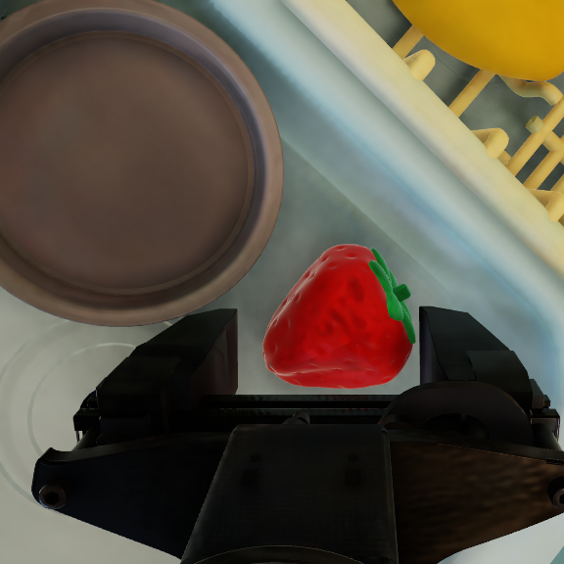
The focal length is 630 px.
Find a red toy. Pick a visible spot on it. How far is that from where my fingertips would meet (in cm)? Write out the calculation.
Where the fingertips would meet: pixel (330, 346), depth ≈ 17.7 cm
Red toy: pixel (349, 346), depth ≈ 16.4 cm
Ahead = object depth - fingertip depth = 16.4 - 17.7 = -1.3 cm
Right of the fingertips ≈ 0.5 cm
Down from the fingertips ≈ -0.1 cm
Straight-line distance = √(ahead² + right² + down²) = √((-1.3)² + 0.5² + (-0.1)²) = 1.4 cm
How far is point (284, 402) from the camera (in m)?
0.136
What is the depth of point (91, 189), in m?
0.138
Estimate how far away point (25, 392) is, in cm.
18.4
